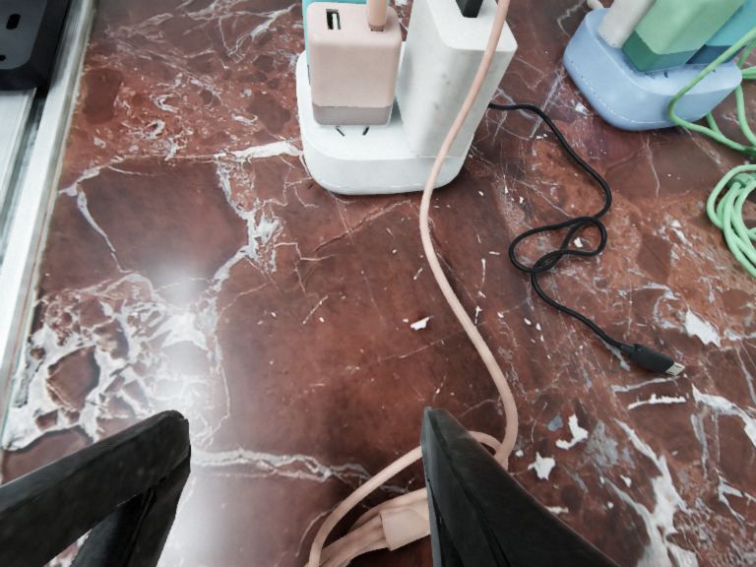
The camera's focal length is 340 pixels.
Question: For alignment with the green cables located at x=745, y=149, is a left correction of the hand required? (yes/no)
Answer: no

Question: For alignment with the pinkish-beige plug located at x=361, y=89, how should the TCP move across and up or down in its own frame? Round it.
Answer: right 1 centimeter / up 9 centimeters

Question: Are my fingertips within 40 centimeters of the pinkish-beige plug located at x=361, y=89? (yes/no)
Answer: yes

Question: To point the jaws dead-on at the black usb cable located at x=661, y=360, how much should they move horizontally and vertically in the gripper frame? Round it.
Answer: right 16 centimeters; down 4 centimeters

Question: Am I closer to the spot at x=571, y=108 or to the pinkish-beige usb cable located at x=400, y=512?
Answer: the pinkish-beige usb cable located at x=400, y=512

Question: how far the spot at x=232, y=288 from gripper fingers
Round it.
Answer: 12 centimeters

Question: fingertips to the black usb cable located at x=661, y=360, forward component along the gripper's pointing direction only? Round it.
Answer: 8 centimeters

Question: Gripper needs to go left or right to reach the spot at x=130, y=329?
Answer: left

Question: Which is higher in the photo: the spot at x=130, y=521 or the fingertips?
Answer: the fingertips

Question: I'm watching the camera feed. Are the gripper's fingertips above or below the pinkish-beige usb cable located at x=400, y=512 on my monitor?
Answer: above

